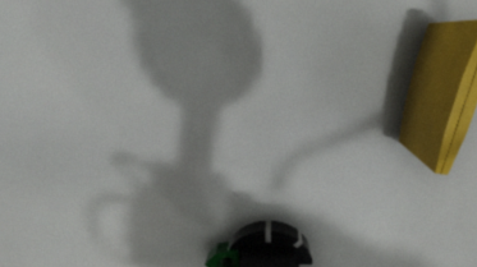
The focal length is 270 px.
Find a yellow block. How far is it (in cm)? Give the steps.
Position in the image: (457, 72)
Edges: (420, 160), (467, 20)
Size in pixels = √((467 - 420)² + (160 - 20)²) = 148 px
Physical size ≈ 4.3 cm
Distance = focal length · physical size / size in pixels = 270 · 4.3 / 148 = 7.8 cm
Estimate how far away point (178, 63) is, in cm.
10.0
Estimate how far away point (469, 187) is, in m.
0.119
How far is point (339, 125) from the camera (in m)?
0.109
